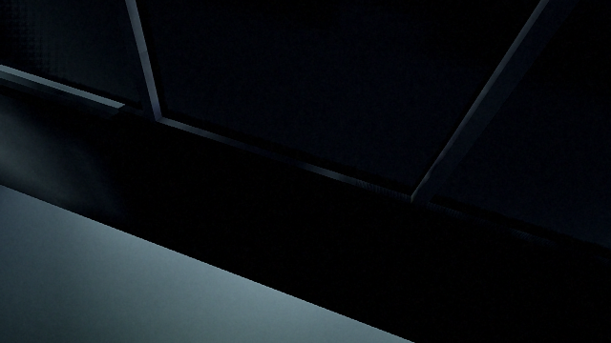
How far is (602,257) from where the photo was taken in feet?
2.954

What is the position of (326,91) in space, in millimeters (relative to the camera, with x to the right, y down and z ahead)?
(66, -245, 817)

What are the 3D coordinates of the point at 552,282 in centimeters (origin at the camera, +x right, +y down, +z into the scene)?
(86.8, 39.1, 93.6)

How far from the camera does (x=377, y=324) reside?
1.532m

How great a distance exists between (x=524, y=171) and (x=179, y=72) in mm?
1155

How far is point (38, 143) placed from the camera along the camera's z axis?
4.457 ft

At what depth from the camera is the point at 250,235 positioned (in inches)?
52.19

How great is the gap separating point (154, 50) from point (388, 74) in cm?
77.3

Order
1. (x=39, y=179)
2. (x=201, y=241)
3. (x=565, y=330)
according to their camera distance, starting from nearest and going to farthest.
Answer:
1. (x=565, y=330)
2. (x=201, y=241)
3. (x=39, y=179)

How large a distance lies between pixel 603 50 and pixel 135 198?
182.5 cm

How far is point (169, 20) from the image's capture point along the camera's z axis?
82.0cm

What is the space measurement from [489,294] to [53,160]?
2.193 meters

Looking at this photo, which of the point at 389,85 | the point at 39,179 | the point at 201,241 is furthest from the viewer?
the point at 39,179

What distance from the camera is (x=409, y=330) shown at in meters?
1.465

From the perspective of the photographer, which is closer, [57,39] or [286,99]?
[286,99]

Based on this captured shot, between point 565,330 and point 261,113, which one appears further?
point 565,330

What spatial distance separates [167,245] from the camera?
168.9 centimetres

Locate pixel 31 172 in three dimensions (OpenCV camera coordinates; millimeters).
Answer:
(-1644, 9, 1599)

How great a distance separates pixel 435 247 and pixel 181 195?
1.130 metres

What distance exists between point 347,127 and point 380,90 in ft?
0.520

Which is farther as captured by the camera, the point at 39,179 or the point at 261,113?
the point at 39,179

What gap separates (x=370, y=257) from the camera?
3.777 feet

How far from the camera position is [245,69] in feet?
2.782
